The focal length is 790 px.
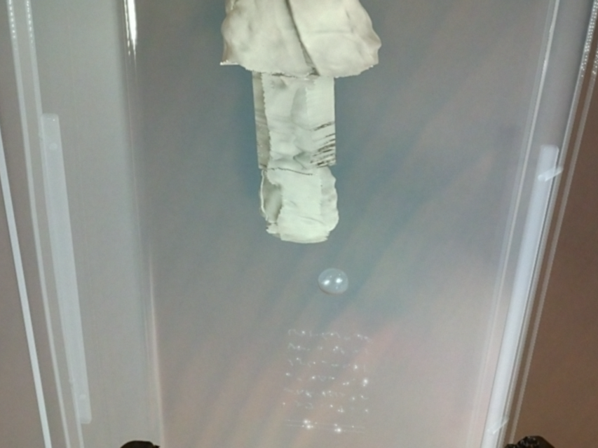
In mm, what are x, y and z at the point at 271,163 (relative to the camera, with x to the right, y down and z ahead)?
(-7, -15, 193)

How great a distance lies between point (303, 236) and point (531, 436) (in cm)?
12.1

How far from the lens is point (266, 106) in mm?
186

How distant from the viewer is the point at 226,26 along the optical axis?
7.21 inches

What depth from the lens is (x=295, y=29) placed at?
0.18m

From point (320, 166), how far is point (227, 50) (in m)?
0.04

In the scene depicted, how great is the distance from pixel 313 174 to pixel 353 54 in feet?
0.10

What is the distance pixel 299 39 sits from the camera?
18.0cm

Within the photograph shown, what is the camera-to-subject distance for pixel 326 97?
0.19 meters

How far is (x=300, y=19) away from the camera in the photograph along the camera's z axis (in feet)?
0.58

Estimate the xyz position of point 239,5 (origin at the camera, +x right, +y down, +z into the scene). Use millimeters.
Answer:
(-14, -50, 180)

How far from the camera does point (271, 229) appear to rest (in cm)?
20.9

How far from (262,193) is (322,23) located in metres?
0.05

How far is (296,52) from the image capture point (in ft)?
0.59
